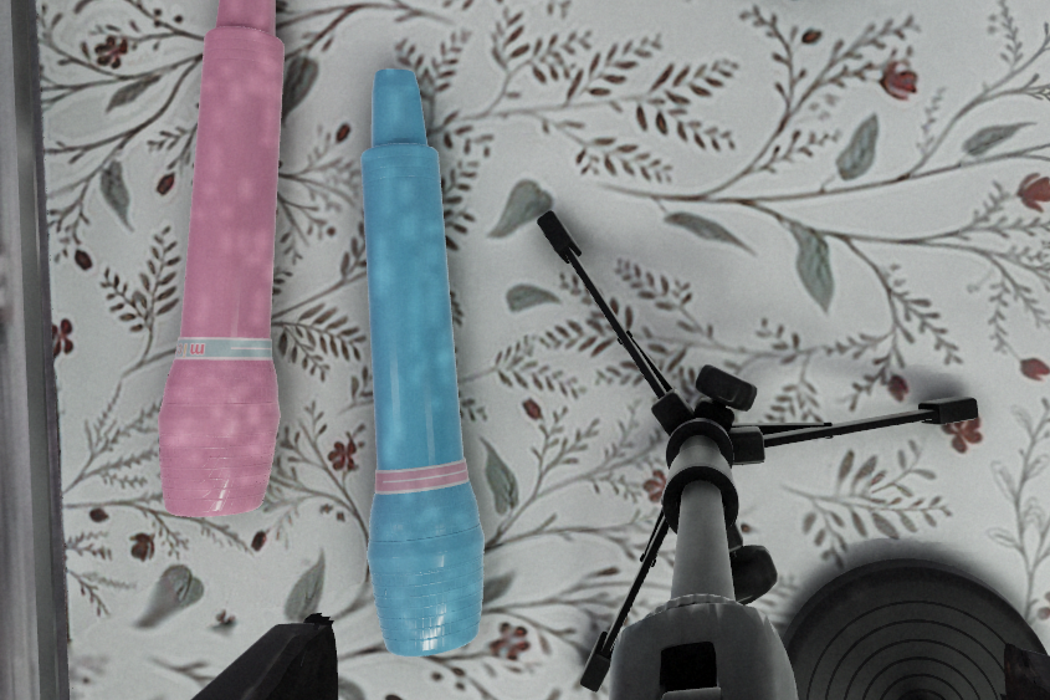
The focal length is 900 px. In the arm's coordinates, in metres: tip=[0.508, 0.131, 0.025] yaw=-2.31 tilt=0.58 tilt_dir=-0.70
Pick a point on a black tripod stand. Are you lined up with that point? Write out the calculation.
Black tripod stand: pixel (702, 612)
Going straight down, the gripper lands at: (661, 657)
Offset right in the image ≈ 0.005 m
Offset up in the image ≈ 0.006 m
Image right, in the arm's axes = (cos(yaw), sin(yaw)) = (cos(-2.31), sin(-2.31)) = (-0.674, -0.739)
Image up, in the arm's axes = (-sin(yaw), cos(yaw)) = (0.739, -0.674)
Move = offset right × image right + offset up × image up = 0.005 × (-0.674, -0.739) + 0.006 × (0.739, -0.674) = (0.001, -0.008) m
Target = tip + move = (0.508, 0.131) + (0.001, -0.008) = (0.509, 0.123) m
Distance to move = √(0.001² + (-0.008)²) = 0.008 m
Lined up (within 0.02 m)? 0.008 < 0.02, so yes
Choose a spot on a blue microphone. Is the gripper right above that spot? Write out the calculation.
Blue microphone: pixel (418, 592)
Going straight down, the gripper lands at: (661, 657)
Offset right in the image ≈ -0.099 m
Offset up in the image ≈ -0.066 m (measured parallel to the ground, though from here the point appears above the landing spot)
Image right, in the arm's axes = (cos(yaw), sin(yaw)) = (cos(-2.31), sin(-2.31)) = (-0.674, -0.739)
Image up, in the arm's axes = (-sin(yaw), cos(yaw)) = (0.739, -0.674)
Move = offset right × image right + offset up × image up = -0.099 × (-0.674, -0.739) + (-0.066) × (0.739, -0.674) = (0.018, 0.118) m
Target = tip + move = (0.508, 0.131) + (0.018, 0.118) = (0.526, 0.249) m
Distance to move = √(0.018² + 0.118²) = 0.119 m
Lined up (within 0.02 m)? 0.119 ≥ 0.02, so no
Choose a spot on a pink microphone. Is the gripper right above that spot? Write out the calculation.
Pink microphone: pixel (241, 149)
Going straight down, the gripper lands at: (661, 657)
Offset right in the image ≈ -0.187 m
Offset up in the image ≈ 0.104 m
Image right, in the arm's axes = (cos(yaw), sin(yaw)) = (cos(-2.31), sin(-2.31)) = (-0.674, -0.739)
Image up, in the arm's axes = (-sin(yaw), cos(yaw)) = (0.739, -0.674)
Move = offset right × image right + offset up × image up = -0.187 × (-0.674, -0.739) + 0.104 × (0.739, -0.674) = (0.203, 0.068) m
Target = tip + move = (0.508, 0.131) + (0.203, 0.068) = (0.711, 0.199) m
Distance to move = √(0.203² + 0.068²) = 0.214 m
Lined up (within 0.02 m)? 0.214 ≥ 0.02, so no
